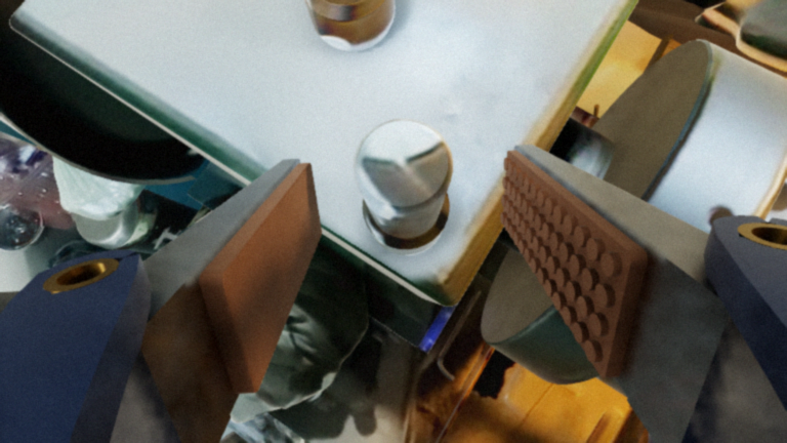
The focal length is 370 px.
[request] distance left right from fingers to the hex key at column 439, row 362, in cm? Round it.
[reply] 4 cm to the right
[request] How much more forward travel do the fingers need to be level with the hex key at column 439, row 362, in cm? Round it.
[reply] 20 cm
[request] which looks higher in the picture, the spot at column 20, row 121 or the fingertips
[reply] The spot at column 20, row 121
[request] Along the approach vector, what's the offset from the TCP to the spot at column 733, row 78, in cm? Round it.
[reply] 6 cm
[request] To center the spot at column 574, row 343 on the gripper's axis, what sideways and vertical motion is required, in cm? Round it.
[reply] 7 cm to the right; 8 cm down
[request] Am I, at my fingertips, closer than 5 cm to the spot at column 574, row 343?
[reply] No
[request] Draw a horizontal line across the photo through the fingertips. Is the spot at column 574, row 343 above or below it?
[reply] Below
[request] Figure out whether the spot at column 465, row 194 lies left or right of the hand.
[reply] Right
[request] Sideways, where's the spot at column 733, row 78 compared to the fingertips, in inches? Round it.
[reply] 5 in to the right
